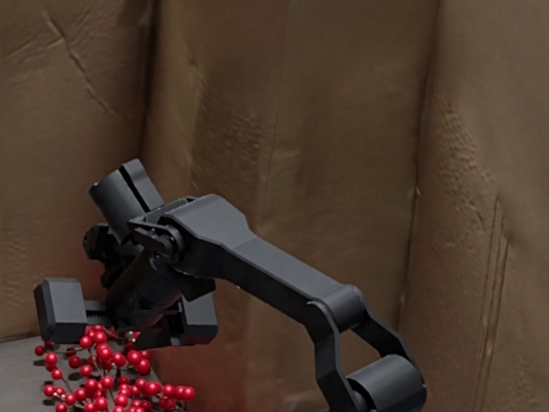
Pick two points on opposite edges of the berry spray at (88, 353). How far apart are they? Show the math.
True span: about 5.1 cm
Edge pixels: (80, 372), (98, 332)
Apparent span = sqrt((98 - 80)^2 + (372 - 332)^2) = 44 px
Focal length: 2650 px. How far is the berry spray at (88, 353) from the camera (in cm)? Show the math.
Distance = focal length * true span / apparent span = 2650 * 5.1 / 44 = 307.2 cm
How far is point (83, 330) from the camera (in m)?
2.58
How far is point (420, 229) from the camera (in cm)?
281.7
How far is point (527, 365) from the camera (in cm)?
267.9
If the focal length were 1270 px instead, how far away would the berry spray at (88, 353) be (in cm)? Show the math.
Distance = focal length * true span / apparent span = 1270 * 5.1 / 44 = 147.2 cm
